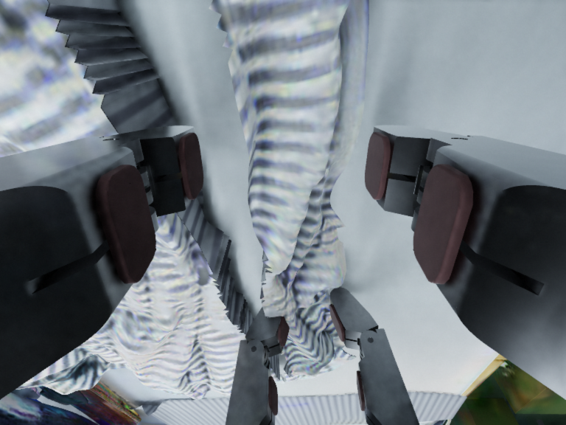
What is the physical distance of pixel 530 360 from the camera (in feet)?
0.162

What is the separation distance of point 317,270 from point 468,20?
209 millimetres

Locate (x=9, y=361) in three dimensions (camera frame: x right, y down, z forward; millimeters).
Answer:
(-49, 27, 46)

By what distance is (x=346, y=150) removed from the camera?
19.1 cm

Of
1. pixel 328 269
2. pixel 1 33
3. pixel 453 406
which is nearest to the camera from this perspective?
pixel 1 33

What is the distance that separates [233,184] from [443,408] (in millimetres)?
602

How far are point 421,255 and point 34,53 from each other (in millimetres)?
158

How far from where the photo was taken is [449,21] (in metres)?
0.147

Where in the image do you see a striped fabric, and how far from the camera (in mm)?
(298, 77), 125 mm

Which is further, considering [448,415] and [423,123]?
[448,415]

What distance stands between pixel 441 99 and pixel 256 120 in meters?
0.128

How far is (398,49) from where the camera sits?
0.155m

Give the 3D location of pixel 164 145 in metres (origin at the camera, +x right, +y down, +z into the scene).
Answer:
(-0.048, -0.027, 0.105)

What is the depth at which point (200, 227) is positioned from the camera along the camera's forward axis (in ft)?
0.716

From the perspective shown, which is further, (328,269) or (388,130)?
(328,269)

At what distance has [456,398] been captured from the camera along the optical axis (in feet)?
1.529

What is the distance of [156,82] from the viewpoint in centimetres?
16.5

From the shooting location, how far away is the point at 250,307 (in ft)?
1.028
